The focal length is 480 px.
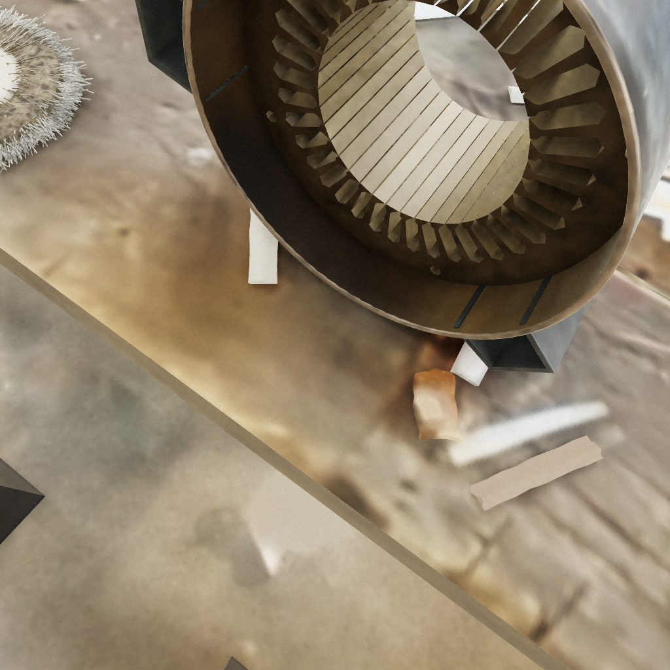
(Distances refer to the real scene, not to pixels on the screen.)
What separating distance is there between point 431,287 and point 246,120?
0.093 metres

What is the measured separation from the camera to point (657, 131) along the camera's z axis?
3.72 inches

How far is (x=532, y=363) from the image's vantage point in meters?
0.165

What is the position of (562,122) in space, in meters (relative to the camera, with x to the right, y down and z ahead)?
(0.057, -0.053, 0.120)

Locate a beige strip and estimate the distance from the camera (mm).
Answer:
(485, 494), 165 mm

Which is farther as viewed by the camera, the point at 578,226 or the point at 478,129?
the point at 478,129

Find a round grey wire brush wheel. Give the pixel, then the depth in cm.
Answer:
(44,97), 21.0 cm

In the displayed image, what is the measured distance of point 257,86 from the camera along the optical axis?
0.554 ft

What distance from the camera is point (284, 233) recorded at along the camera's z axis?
7.57 inches

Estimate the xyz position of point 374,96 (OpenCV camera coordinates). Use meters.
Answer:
(0.015, -0.089, 0.180)

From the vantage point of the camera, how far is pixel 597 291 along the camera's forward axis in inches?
4.65

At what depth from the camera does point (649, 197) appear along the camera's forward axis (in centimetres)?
10.7

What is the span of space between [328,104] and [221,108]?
0.120ft

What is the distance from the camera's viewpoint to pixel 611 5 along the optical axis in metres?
0.080

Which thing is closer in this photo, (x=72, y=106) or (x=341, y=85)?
(x=341, y=85)

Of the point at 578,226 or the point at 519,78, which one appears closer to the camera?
the point at 519,78

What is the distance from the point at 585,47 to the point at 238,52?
106 millimetres

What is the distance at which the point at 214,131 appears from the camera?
0.539ft

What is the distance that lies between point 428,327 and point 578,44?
0.317ft
